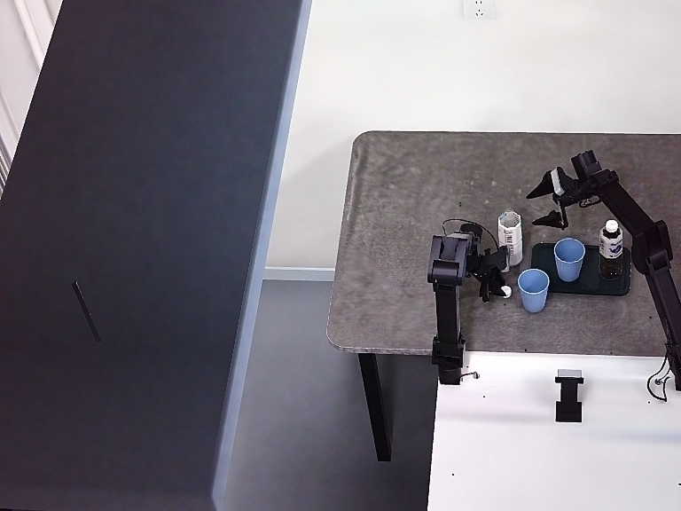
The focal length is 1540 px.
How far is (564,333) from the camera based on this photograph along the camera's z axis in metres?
4.07

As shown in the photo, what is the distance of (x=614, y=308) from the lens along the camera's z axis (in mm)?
4102

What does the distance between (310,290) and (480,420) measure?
1.36m

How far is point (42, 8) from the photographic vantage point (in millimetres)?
3538

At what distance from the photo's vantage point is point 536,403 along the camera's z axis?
3947mm

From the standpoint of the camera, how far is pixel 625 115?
14.456ft

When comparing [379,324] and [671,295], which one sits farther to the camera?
[379,324]

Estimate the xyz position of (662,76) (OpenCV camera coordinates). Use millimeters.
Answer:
(895, -496, 4266)

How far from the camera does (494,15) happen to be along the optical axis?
163.11 inches

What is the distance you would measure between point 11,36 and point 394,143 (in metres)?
1.32

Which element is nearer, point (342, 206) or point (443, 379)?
point (443, 379)

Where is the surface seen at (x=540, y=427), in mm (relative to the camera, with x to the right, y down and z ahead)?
(508, 436, 3901)

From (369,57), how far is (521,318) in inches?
33.89

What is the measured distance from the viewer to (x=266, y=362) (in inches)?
197.78

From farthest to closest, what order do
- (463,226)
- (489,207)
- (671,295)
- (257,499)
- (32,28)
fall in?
(257,499) > (489,207) > (463,226) > (671,295) > (32,28)

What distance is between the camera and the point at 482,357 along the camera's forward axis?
4.05m

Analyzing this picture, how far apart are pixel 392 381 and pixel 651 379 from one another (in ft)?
3.82

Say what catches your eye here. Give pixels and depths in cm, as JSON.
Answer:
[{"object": "blue cup", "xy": [536, 278], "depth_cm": 409.8}]
